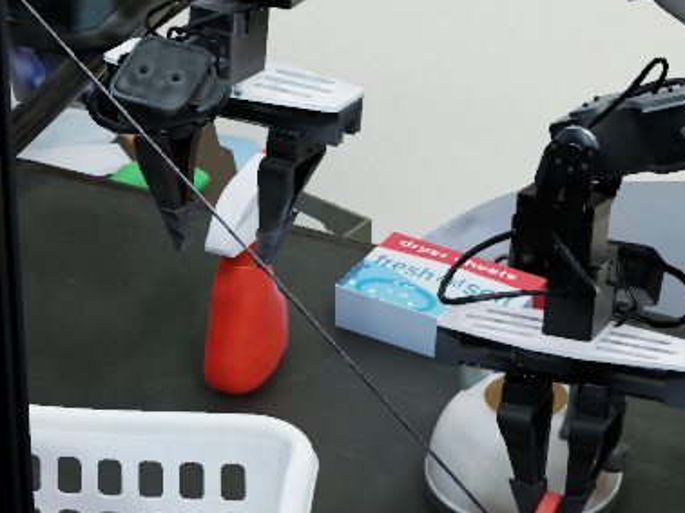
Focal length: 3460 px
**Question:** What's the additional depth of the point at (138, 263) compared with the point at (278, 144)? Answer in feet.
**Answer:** Approx. 1.5 feet

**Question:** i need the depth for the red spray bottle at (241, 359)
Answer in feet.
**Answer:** Approx. 7.5 feet

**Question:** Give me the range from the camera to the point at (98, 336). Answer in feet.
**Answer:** Approx. 7.7 feet

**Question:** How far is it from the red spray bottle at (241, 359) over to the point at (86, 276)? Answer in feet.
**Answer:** Approx. 0.6 feet

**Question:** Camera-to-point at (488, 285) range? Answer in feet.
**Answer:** Approx. 7.7 feet

